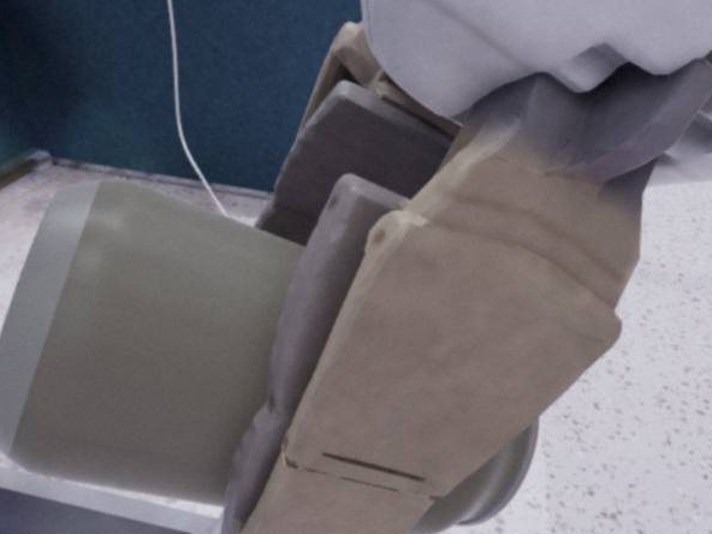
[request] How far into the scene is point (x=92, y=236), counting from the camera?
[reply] 11.1 centimetres
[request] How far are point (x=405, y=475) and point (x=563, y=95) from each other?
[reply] 6.8 centimetres
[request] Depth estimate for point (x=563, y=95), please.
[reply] 8.4 centimetres
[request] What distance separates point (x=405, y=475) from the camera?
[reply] 10.8 centimetres
